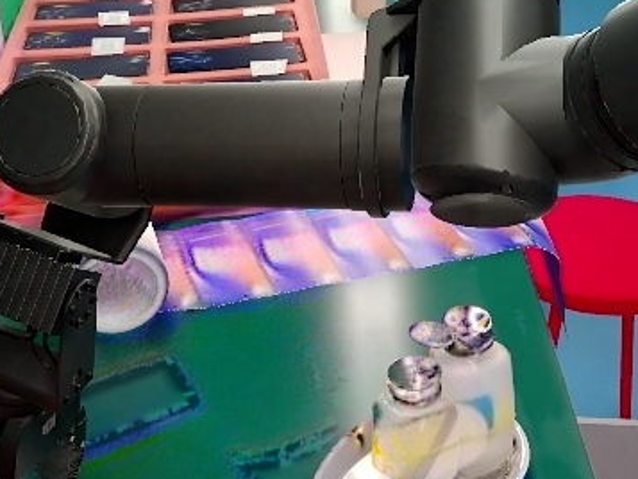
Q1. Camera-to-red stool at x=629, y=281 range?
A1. The red stool at x=629, y=281 sits about 1652 mm away.

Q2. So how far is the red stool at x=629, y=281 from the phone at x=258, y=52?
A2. That's roughly 667 mm.

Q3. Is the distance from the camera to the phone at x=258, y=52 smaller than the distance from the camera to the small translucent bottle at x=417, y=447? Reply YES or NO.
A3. NO.

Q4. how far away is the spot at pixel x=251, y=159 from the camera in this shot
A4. Looks like 625 mm.

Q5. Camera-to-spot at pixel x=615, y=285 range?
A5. Estimated at 1644 mm.

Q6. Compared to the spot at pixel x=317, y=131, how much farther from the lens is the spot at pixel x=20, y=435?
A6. It's 93 mm farther away.

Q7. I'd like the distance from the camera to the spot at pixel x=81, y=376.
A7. Estimated at 711 mm.

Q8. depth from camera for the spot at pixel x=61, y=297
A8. Roughly 655 mm.

